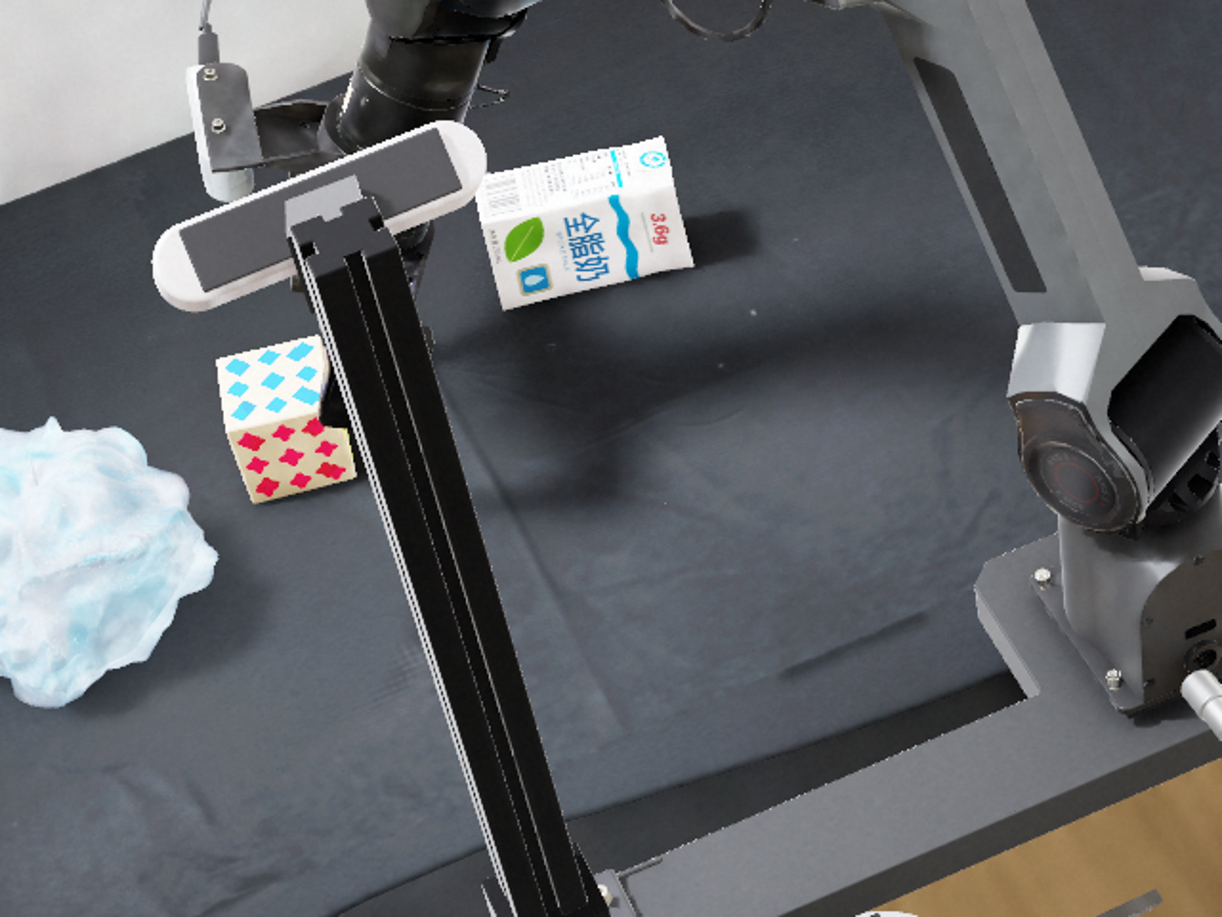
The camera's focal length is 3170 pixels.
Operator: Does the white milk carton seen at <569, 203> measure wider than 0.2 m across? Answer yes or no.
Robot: no
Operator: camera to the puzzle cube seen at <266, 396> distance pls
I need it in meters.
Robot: approximately 1.63 m
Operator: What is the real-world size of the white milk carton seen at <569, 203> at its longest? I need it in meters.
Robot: approximately 0.10 m
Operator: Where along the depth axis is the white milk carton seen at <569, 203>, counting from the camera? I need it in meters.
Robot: approximately 1.68 m
